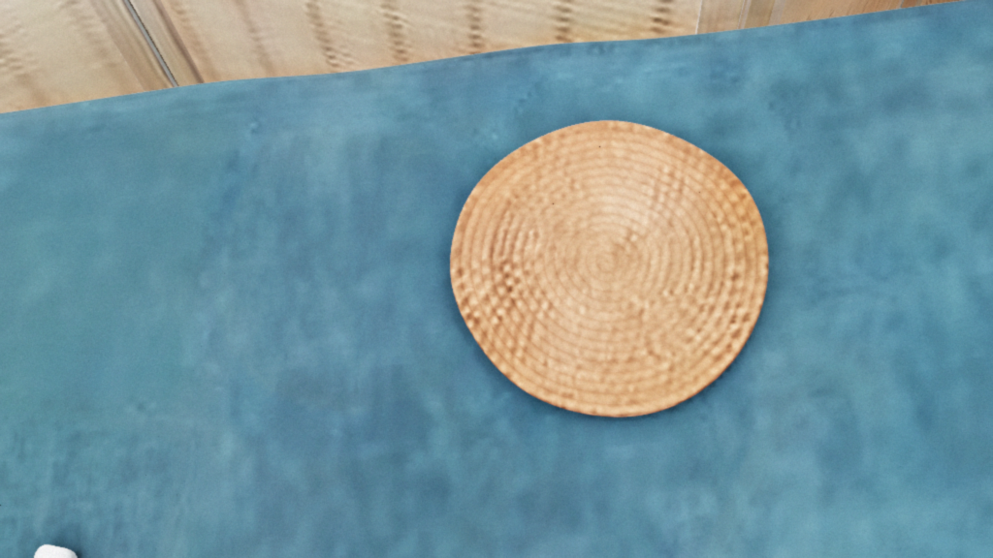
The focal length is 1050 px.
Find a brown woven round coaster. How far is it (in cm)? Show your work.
Location: (658, 278)
Edge pixels: (458, 218), (758, 318)
Span in pixels = √((758 − 458)² + (318 − 218)²) = 316 px
Physical span ≈ 15.1 cm
Depth = focal length × physical span / span in pixels = 1050 × 15.1 / 316 = 50.2 cm
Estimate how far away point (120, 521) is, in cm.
47.6
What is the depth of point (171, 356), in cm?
50.6
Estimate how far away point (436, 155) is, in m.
0.541
